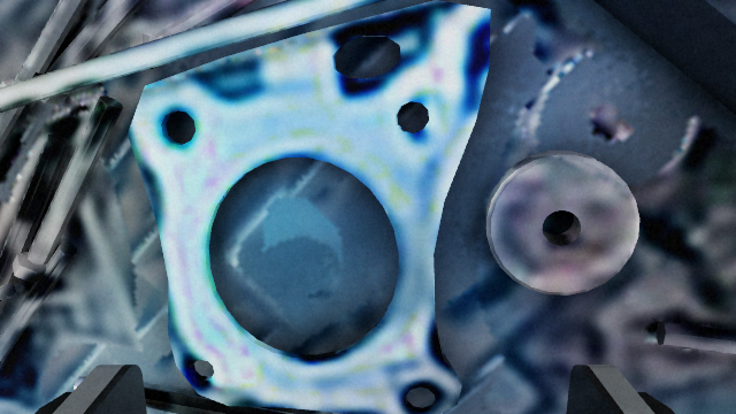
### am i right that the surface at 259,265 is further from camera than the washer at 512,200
Yep.

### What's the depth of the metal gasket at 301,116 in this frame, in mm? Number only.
120

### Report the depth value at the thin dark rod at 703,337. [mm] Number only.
119

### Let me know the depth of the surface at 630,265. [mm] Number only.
124

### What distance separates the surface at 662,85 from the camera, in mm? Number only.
114

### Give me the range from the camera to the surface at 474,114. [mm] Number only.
112

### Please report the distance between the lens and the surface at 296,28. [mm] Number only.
127

